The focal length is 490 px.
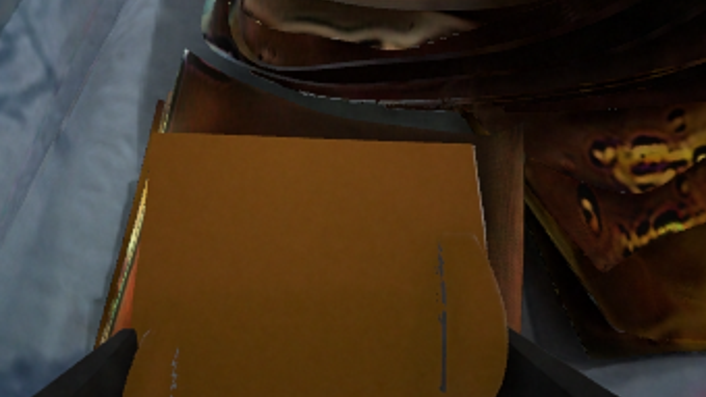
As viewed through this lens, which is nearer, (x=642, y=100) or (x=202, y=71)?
(x=202, y=71)

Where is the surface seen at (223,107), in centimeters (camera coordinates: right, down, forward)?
(-4.7, -3.3, 16.7)

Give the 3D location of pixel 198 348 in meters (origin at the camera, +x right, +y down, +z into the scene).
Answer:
(-0.034, 0.032, 0.108)

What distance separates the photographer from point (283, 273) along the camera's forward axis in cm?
11.0

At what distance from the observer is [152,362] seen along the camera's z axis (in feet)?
0.327

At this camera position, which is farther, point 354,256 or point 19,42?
point 19,42

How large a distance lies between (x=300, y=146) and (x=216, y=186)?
21 millimetres

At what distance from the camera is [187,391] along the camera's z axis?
109 mm

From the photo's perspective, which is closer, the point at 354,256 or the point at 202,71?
the point at 354,256

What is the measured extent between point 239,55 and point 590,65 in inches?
4.77

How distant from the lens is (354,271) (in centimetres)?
11.0

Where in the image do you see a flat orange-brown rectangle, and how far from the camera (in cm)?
(320, 314), 11.0 cm

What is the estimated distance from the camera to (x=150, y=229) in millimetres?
108

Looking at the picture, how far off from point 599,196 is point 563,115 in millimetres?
33

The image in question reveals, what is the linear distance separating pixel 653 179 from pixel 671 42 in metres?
0.058

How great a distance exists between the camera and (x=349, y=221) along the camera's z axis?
112 mm

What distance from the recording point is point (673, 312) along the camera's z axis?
0.213 metres

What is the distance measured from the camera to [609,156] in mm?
202
